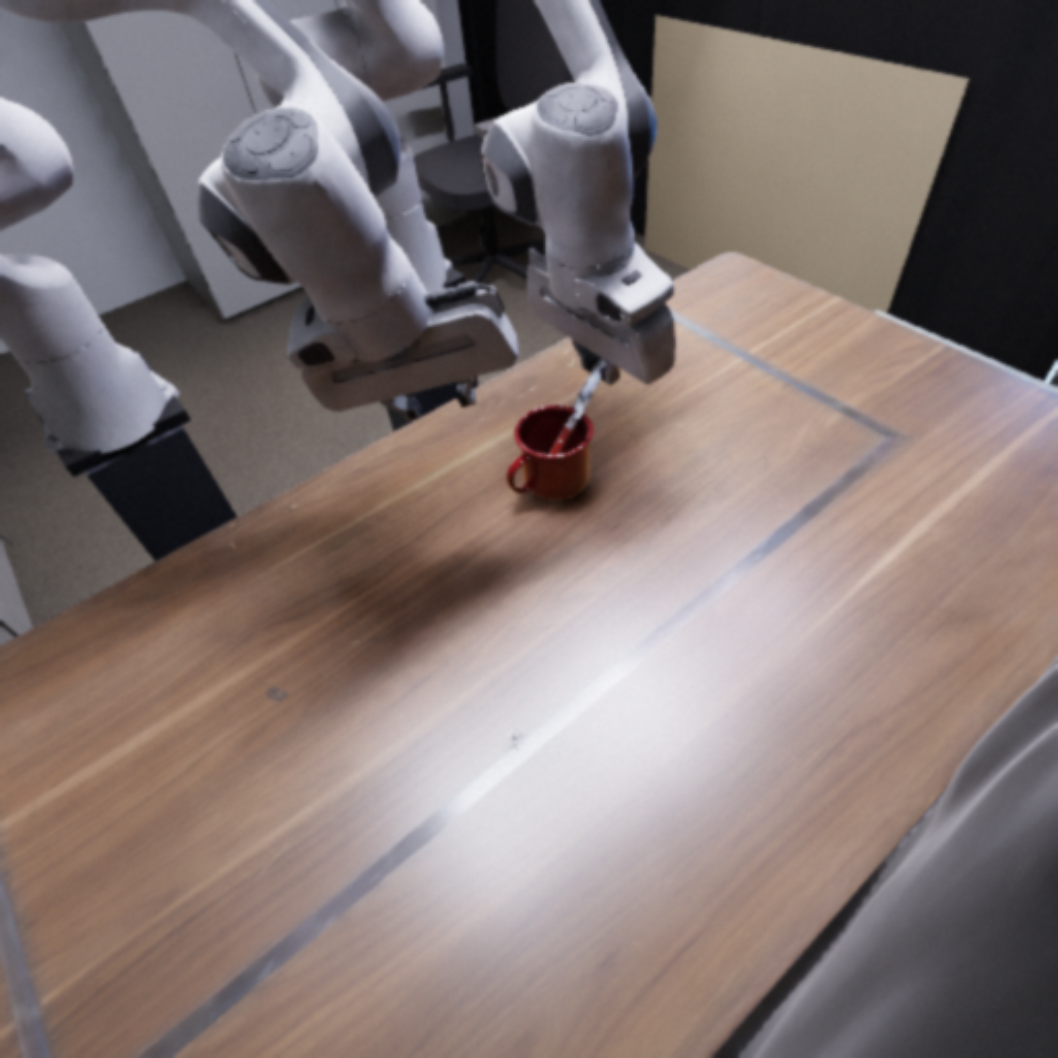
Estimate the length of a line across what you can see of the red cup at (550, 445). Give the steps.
Real span ≈ 11.2 cm
Endpoints: (545, 497), (554, 405)
Span in pixels = √((554 - 545)² + (497 - 405)²) = 92 px
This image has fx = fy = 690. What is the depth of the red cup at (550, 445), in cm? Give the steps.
Distance = focal length · real span / span in pixels = 690 · 11.2 / 92 = 84.0 cm
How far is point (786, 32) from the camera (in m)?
2.06
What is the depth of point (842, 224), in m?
2.20
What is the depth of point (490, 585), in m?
0.77
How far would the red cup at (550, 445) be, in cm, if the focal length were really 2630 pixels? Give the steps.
Distance = focal length · real span / span in pixels = 2630 · 11.2 / 92 = 320.2 cm
